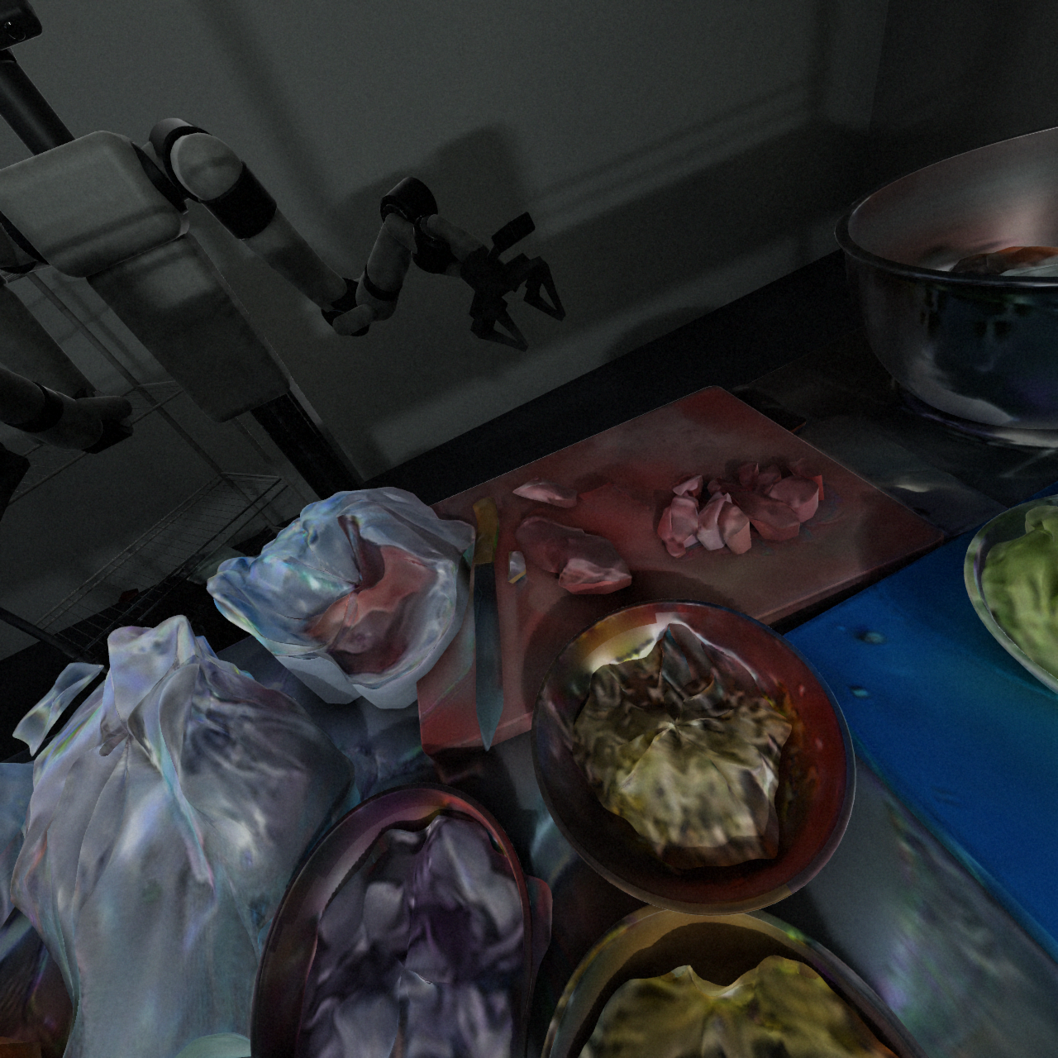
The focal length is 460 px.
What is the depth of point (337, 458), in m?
1.148
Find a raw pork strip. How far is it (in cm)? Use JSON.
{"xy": [534, 488], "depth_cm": 52.4}
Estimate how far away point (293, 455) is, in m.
1.089
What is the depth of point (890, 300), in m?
0.387
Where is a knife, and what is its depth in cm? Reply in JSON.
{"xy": [484, 705], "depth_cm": 36.7}
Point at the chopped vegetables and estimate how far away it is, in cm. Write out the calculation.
Location: (640, 733)
Edges: (630, 823), (757, 685)
Span in pixels = √((757 − 630)² + (823 − 685)²) = 188 px
Actual span ≈ 12.3 cm
Distance from the camera = focal length × actual span / span in pixels = 460 × 12.3 / 188 = 30.1 cm
